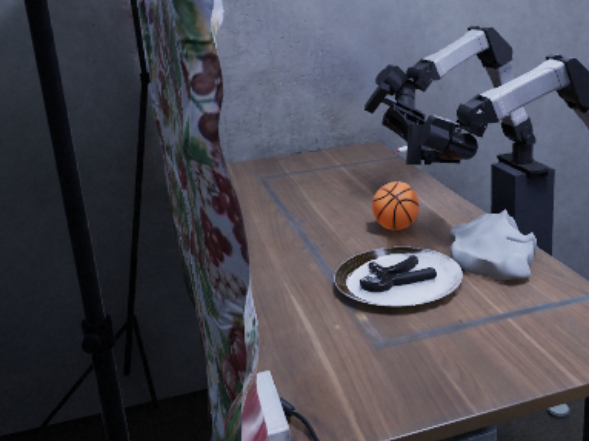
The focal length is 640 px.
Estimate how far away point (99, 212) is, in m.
2.141
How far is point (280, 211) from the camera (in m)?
1.743
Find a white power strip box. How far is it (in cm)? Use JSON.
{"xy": [274, 421], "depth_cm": 85.6}
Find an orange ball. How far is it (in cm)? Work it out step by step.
Position in the image: (402, 203)
Edge pixels: (379, 189), (412, 222)
Span in the image = sqrt((412 - 379)^2 + (222 - 189)^2) = 47 px
Actual span ≈ 11.5 cm
Depth = focal length * actual span / span in the image = 640 * 11.5 / 47 = 156.6 cm
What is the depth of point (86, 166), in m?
2.093
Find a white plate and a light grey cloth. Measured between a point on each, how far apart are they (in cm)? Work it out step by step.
White plate: at (422, 292), depth ≈ 126.1 cm
Light grey cloth: at (503, 240), depth ≈ 134.2 cm
Offset across the image ≈ 20.1 cm
Depth offset = 134.2 - 126.1 = 8.1 cm
Distance = sqrt(offset across the image^2 + depth offset^2) = sqrt(20.1^2 + 8.1^2) = 21.7 cm
